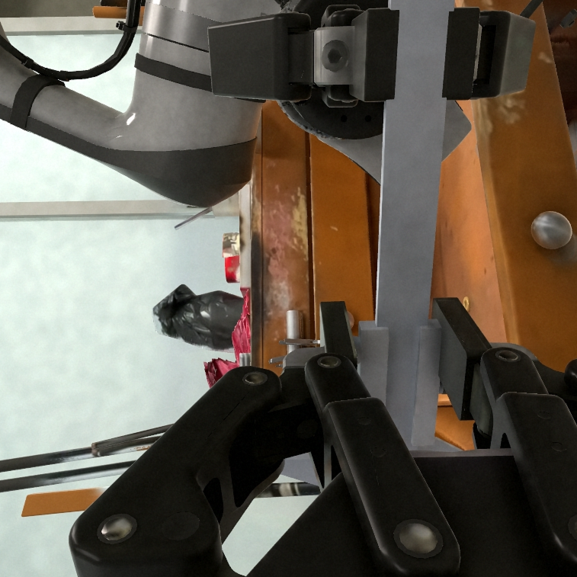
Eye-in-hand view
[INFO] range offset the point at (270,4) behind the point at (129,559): 26.2 centimeters
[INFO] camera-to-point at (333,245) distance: 71.1 centimeters
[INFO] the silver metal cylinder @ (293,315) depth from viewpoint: 68.7 centimeters
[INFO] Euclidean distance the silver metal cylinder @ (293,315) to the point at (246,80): 50.5 centimeters
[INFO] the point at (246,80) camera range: 19.5 centimeters
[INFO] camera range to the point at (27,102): 37.1 centimeters
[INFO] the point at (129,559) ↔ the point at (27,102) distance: 37.1 centimeters
